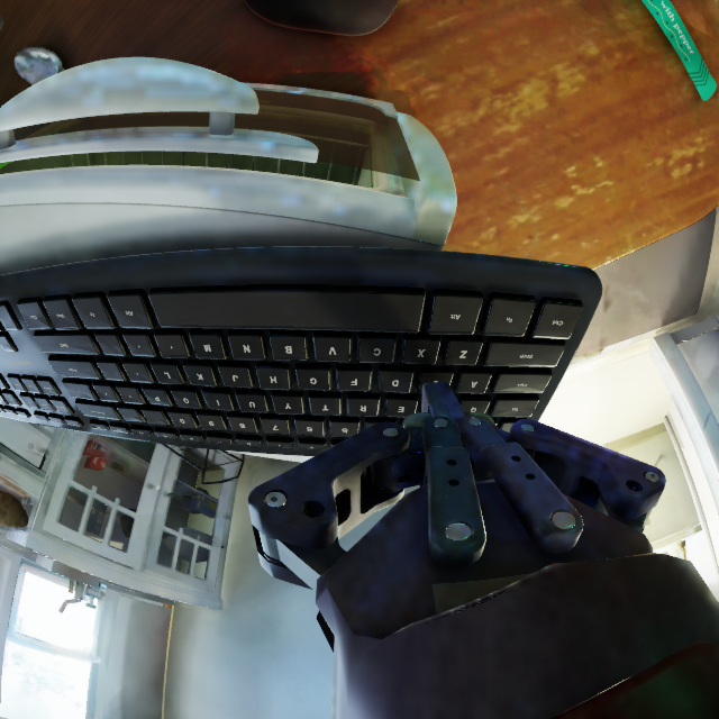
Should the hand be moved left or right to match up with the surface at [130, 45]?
Left.
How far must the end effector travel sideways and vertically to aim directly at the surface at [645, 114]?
Right 244mm and up 228mm.
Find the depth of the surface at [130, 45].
~196mm.
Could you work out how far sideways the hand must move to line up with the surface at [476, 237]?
Right 84mm.
